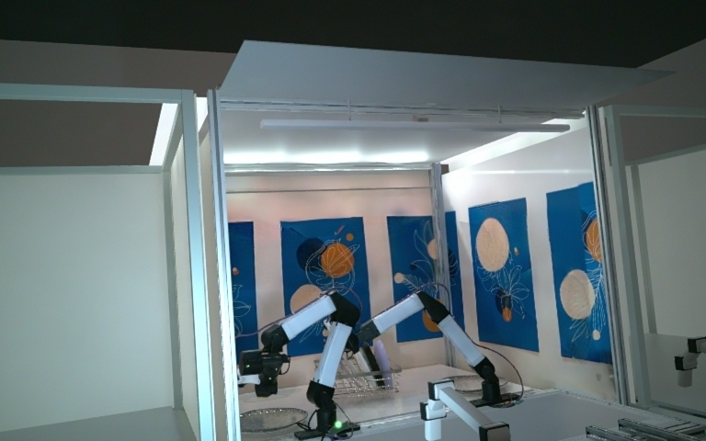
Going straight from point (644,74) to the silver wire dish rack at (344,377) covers 141 cm.
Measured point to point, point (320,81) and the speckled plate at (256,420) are 120 cm apart.
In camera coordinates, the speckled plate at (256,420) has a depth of 201 cm.
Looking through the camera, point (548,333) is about 223 cm away.
